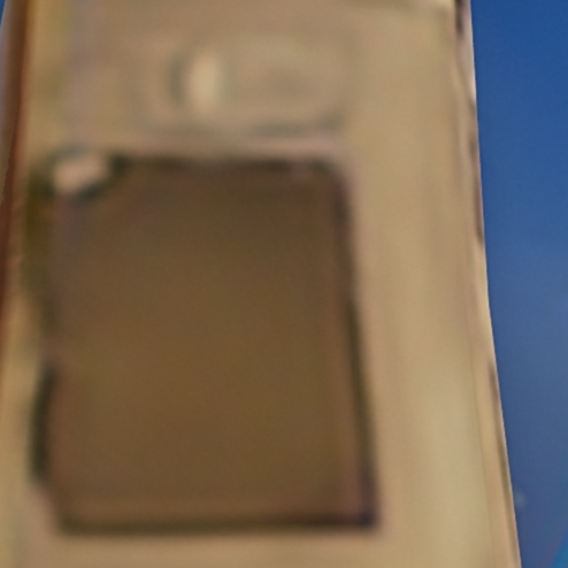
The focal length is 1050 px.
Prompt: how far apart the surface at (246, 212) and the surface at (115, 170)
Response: 13 millimeters

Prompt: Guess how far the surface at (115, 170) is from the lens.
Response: 96 millimeters

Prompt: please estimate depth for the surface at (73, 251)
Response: 94 millimeters

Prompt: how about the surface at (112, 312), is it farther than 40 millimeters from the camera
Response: Yes

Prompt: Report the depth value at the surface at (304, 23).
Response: 101 millimeters

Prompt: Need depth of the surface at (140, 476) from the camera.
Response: 88 millimeters

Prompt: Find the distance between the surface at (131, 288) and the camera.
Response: 93 millimeters

